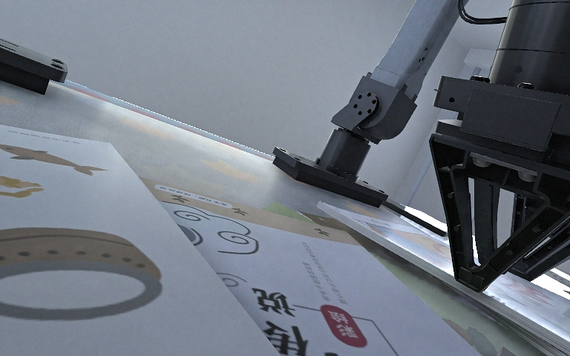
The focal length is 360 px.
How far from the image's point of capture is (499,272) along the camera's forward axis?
0.567 feet

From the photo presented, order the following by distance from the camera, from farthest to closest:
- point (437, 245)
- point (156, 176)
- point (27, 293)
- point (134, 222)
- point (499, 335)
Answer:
1. point (437, 245)
2. point (156, 176)
3. point (499, 335)
4. point (134, 222)
5. point (27, 293)

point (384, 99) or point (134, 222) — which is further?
point (384, 99)

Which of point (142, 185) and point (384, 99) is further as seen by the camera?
point (384, 99)

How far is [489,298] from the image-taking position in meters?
0.185

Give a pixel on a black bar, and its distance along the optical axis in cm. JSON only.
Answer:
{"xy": [418, 218], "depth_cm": 61.2}

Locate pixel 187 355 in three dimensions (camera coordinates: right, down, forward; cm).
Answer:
(-1.5, 2.8, 5.6)

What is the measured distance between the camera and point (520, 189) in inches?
6.46

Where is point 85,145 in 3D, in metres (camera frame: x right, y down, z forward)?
(-0.094, -0.015, 0.169)

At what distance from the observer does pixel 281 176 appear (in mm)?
447

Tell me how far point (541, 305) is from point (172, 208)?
0.810 ft

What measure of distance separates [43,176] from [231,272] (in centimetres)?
6.6

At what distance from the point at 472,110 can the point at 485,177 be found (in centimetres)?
4.5

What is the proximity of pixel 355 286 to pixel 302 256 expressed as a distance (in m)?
0.023

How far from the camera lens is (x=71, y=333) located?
0.053 meters

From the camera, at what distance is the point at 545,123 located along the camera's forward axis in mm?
128

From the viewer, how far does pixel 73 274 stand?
0.219ft

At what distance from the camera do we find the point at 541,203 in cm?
32.4
